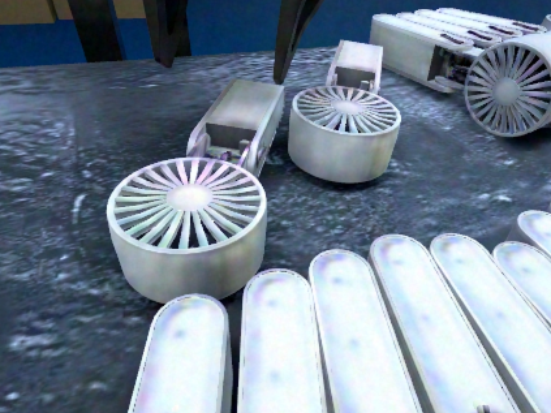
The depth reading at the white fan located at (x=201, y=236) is 15.6 centimetres.
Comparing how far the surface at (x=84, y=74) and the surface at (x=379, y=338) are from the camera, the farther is the surface at (x=84, y=74).
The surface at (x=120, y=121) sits 27.6 centimetres from the camera.
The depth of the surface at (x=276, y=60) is 18.2 centimetres.
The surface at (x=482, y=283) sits 13.9 centimetres from the camera.
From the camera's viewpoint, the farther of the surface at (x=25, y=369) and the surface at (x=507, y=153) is the surface at (x=507, y=153).
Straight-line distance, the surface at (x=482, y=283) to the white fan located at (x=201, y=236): 10.9 centimetres.
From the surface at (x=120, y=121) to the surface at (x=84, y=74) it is 7.7 centimetres.
